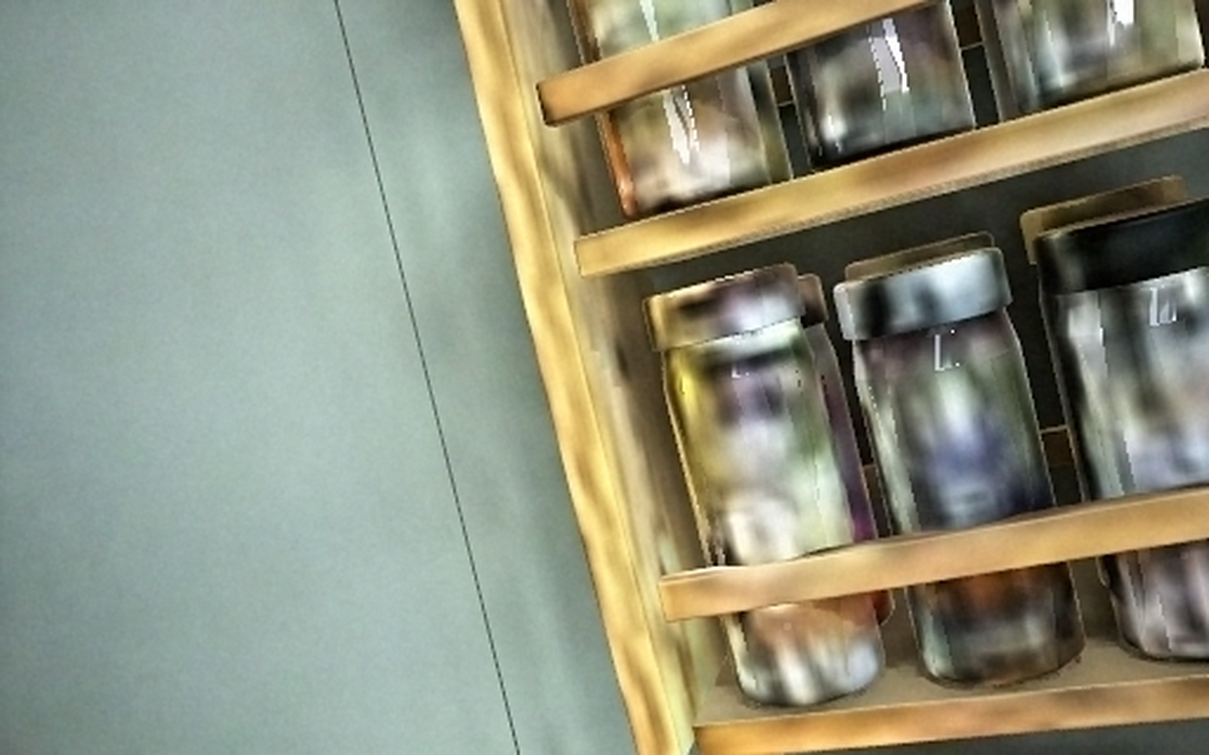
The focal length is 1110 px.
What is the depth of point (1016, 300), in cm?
33.7
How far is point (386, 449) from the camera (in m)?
0.399
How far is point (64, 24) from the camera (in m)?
0.410
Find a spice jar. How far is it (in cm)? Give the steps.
Position in the image: (719, 395)
Edge pixels: (717, 281), (786, 558)
Span in pixels = sqrt((786 - 717)^2 + (558 - 281)^2) = 285 px
True span ≈ 7.0 cm
Depth = focal length * true span / span in pixels = 1110 * 7.0 / 285 = 27.3 cm
